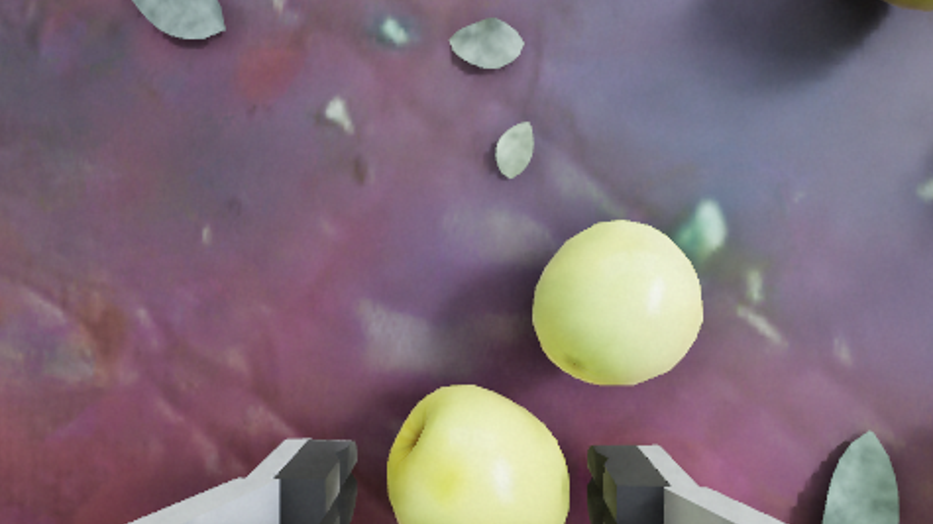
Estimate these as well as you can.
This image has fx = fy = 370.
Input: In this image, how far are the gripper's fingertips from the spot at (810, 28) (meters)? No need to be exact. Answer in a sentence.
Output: Measured at the fingertips, my distance to the spot at (810, 28) is 0.13 meters.
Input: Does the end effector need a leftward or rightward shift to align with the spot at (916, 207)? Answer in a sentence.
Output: The lateral correction needed for the spot at (916, 207) is to the right.
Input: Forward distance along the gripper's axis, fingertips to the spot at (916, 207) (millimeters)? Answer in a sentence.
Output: The approach-axis offset between the TCP and the spot at (916, 207) is 9 millimeters.
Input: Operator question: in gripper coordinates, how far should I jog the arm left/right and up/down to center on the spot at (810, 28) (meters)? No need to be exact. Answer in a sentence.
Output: To line the gripper up with the spot at (810, 28) in its own frame, it should move 0.08 meters to the right and 0.11 meters up.
